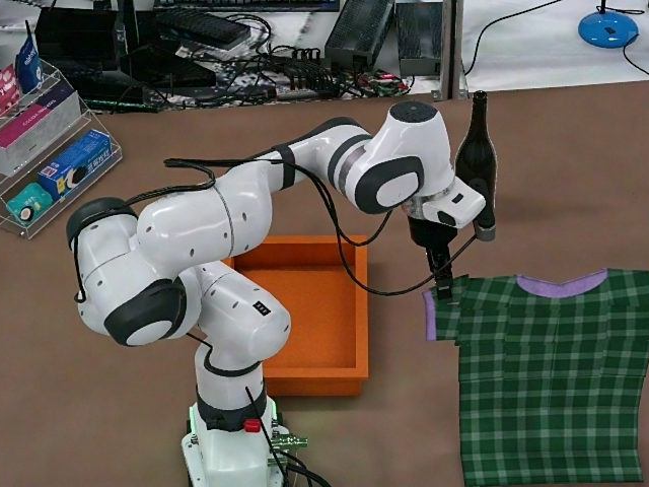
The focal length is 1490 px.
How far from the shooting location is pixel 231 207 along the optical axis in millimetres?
2030

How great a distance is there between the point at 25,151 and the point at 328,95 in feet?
2.322

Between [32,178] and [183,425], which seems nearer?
[183,425]

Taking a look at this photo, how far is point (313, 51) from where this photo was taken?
3.526 m

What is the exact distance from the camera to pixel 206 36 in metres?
3.534

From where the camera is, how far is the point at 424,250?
299.6cm

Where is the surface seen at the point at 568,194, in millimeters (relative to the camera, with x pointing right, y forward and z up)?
(510, 3116, 103)

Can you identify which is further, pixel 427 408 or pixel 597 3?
pixel 597 3

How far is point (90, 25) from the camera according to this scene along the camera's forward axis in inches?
134.84

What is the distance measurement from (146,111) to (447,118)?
67.7 centimetres

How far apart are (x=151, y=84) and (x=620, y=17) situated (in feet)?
3.707

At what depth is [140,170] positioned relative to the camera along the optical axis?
320.2cm

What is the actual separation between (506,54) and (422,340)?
3.217 feet

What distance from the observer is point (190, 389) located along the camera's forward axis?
107.44 inches

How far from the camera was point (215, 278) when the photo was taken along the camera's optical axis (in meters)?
2.348

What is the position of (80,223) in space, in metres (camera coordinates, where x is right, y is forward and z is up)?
(-0.334, 2.037, 0.027)

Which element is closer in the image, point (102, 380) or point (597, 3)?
point (102, 380)
